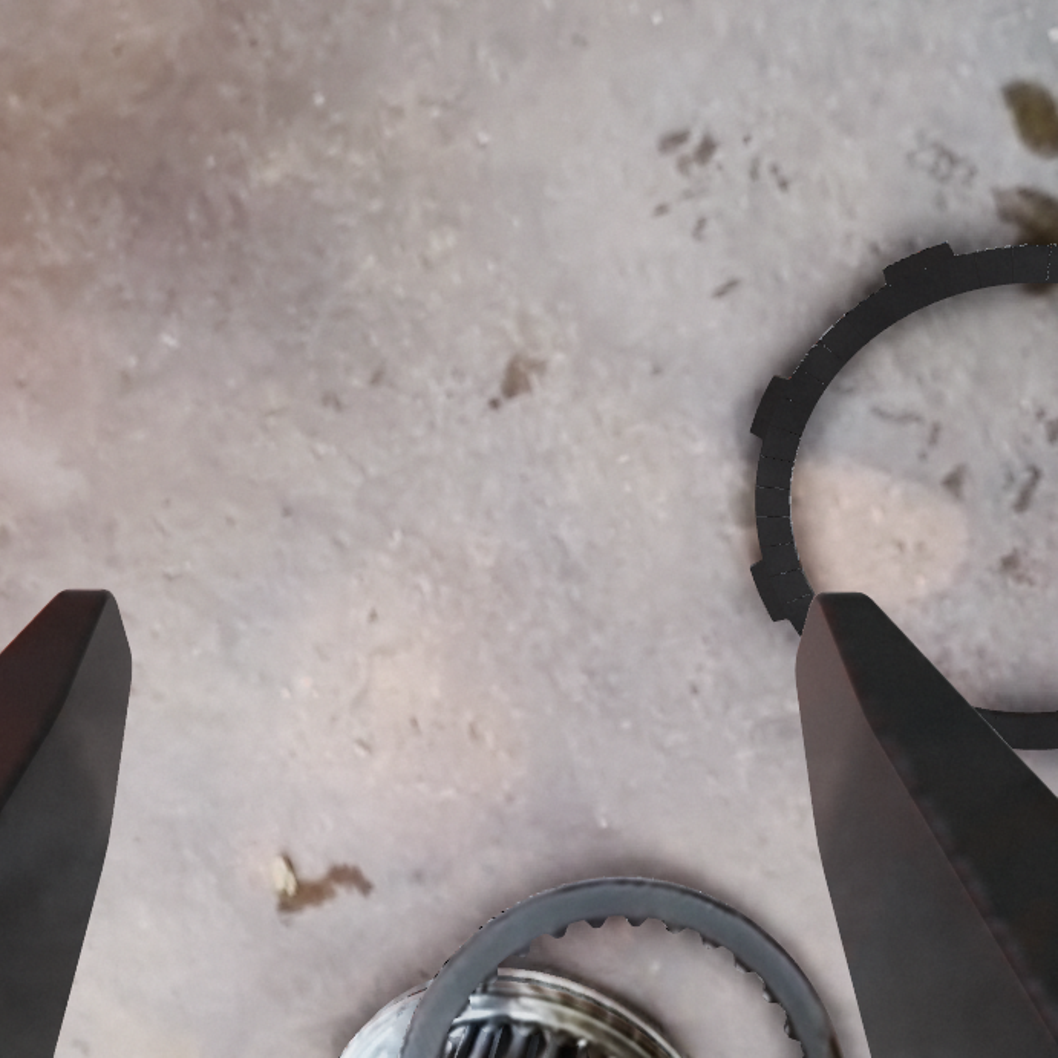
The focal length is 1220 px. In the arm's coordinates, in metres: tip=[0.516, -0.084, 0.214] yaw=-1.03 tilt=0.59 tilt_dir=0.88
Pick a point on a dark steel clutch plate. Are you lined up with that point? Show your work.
Dark steel clutch plate: pixel (478, 965)
Going straight down, the gripper lands at: (646, 382)
Offset right in the picture: about -0.035 m
Offset up in the picture: about -0.144 m
Picture right, in the arm's axes = (cos(yaw), sin(yaw)) = (cos(-1.03), sin(-1.03)) = (0.515, -0.857)
Picture up, in the arm's axes = (-sin(yaw), cos(yaw)) = (0.857, 0.515)
Move = offset right * picture right + offset up * picture up = -0.035 * (0.515, -0.857) + (-0.144) * (0.857, 0.515) = (-0.141, -0.044) m
New position = tip + move = (0.516, -0.084) + (-0.141, -0.044) = (0.375, -0.128) m
Length of the move = sqrt((-0.141)^2 + (-0.044)^2) = 0.148 m
Lined up (within 0.02 m)? 0.148 >= 0.02, so no
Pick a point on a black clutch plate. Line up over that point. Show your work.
Black clutch plate: pixel (790, 594)
Going straight down, the gripper lands at: (646, 382)
Offset right in the picture: about 0.036 m
Offset up in the picture: about -0.049 m
Picture right, in the arm's axes = (cos(yaw), sin(yaw)) = (cos(-1.03), sin(-1.03)) = (0.515, -0.857)
Picture up, in the arm's axes = (-sin(yaw), cos(yaw)) = (0.857, 0.515)
Move = offset right * picture right + offset up * picture up = 0.036 * (0.515, -0.857) + (-0.049) * (0.857, 0.515) = (-0.023, -0.056) m
New position = tip + move = (0.516, -0.084) + (-0.023, -0.056) = (0.493, -0.140) m
Length of the move = sqrt((-0.023)^2 + (-0.056)^2) = 0.061 m
Lined up to begin with (within 0.02 m)? 0.061 >= 0.02, so no
